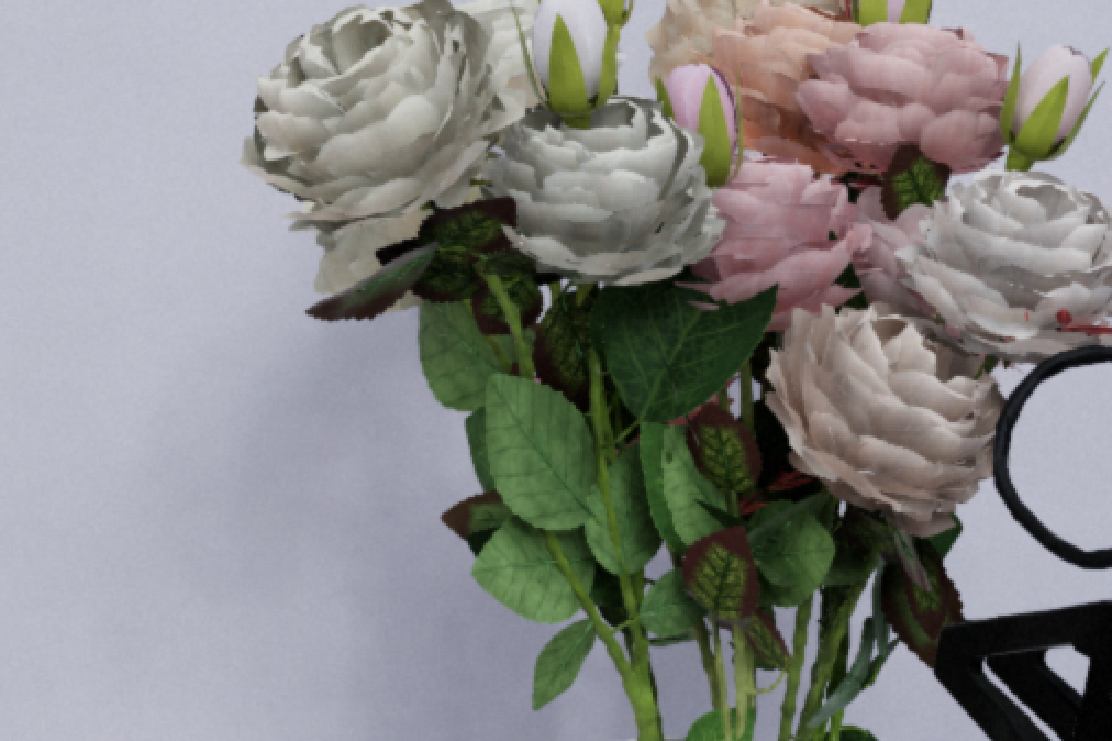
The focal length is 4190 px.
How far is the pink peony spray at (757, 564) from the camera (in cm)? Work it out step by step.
Real size ≈ 4.3 cm
Edge pixels: (682, 578), (834, 550)
Size in pixels = √((834 − 682)² + (578 − 550)²) = 155 px
Depth = focal length × real size / size in pixels = 4190 × 4.3 / 155 = 116.2 cm
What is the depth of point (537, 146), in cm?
110.7
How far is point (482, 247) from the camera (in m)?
1.114
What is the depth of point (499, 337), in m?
1.222
